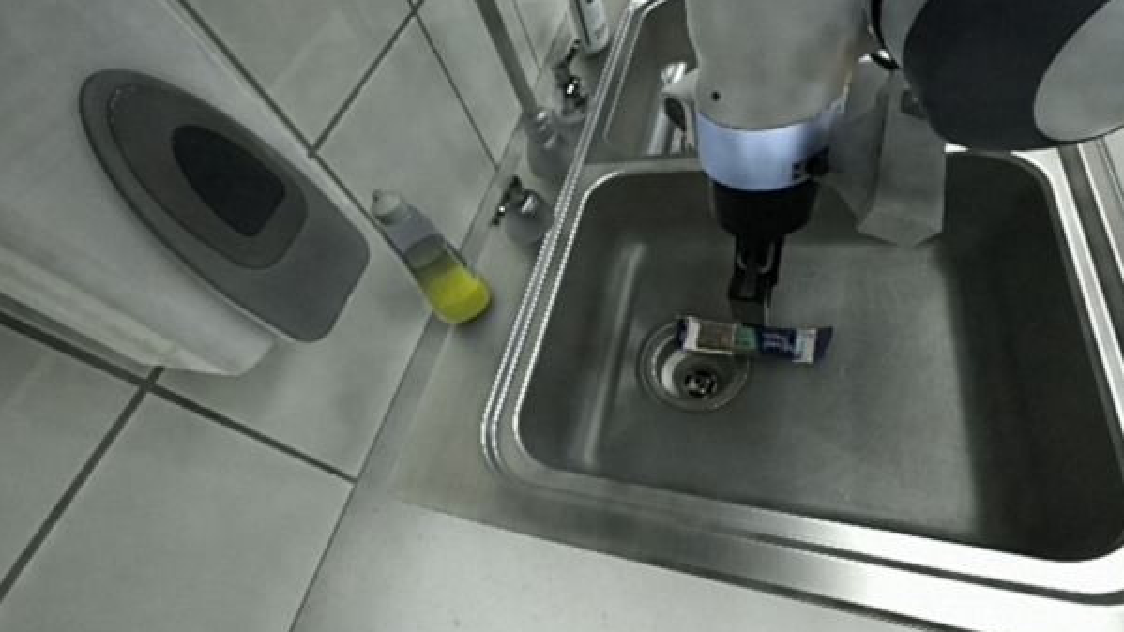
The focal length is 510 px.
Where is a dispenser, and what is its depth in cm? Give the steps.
Location: (297, 246)
Opposite edges: (169, 251), (262, 139)
Span in the image = √((262 - 169)² + (251 - 139)²) = 146 px
Real span ≈ 7.0 cm
Depth = focal length × real span / span in the image = 510 × 7.0 / 146 = 24.5 cm
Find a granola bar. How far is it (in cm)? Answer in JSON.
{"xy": [706, 334], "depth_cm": 56.8}
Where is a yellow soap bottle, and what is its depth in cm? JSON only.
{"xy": [447, 291], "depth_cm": 48.6}
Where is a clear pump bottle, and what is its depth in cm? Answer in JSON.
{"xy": [586, 0], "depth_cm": 66.8}
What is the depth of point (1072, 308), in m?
0.379
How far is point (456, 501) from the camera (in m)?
0.420
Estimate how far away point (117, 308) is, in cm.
22.1
